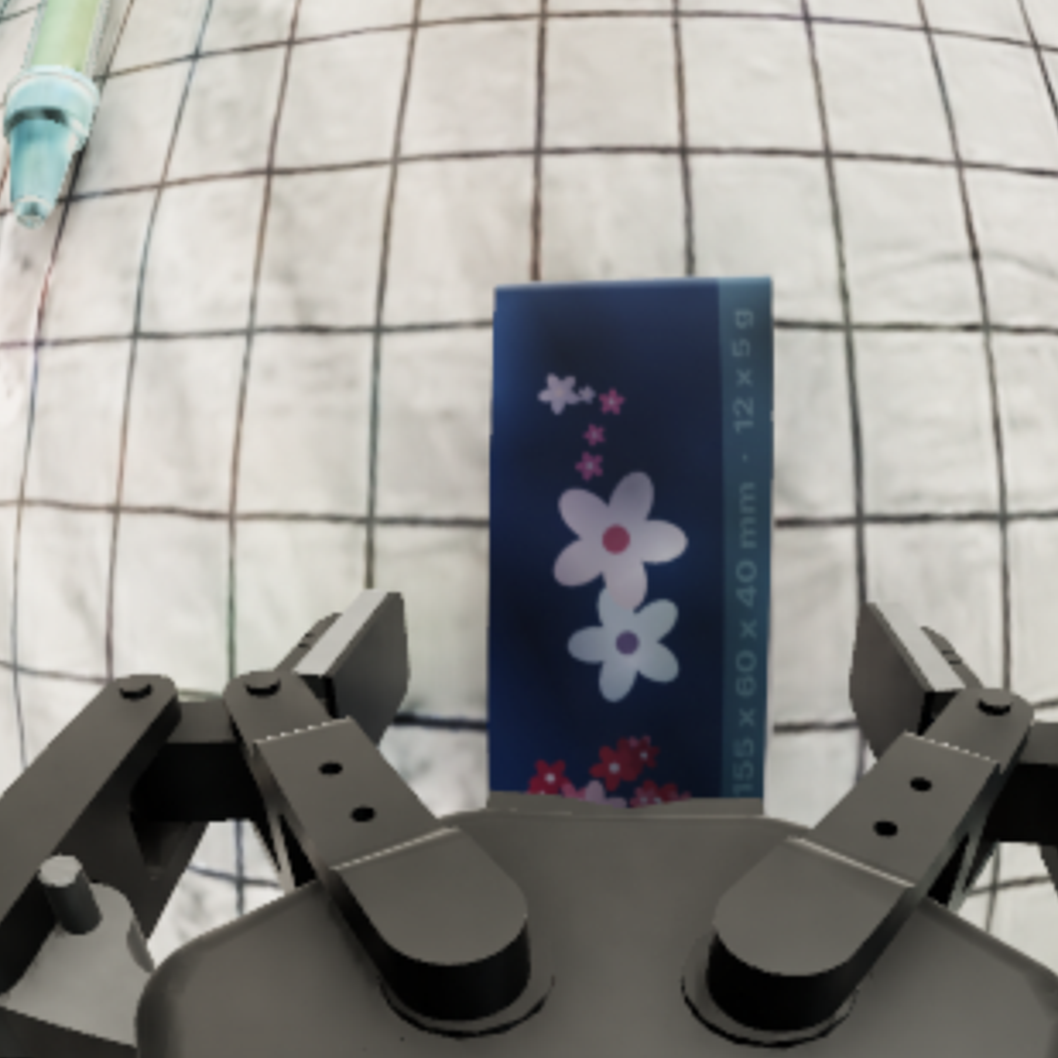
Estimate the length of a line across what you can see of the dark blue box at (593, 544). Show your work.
True size ≈ 5.1 cm
Opposite edges: (489, 544), (773, 544)
Apparent size = 773 - 489 = 284 px
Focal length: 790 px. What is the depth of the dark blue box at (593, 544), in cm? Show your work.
Depth = focal length · true size / apparent size = 790 · 5.1 / 284 = 14.2 cm
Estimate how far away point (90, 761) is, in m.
0.08
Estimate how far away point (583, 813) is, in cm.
7.9
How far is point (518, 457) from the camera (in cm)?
14.2
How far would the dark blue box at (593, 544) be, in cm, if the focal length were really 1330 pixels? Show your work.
Depth = focal length · true size / apparent size = 1330 · 5.1 / 284 = 23.9 cm
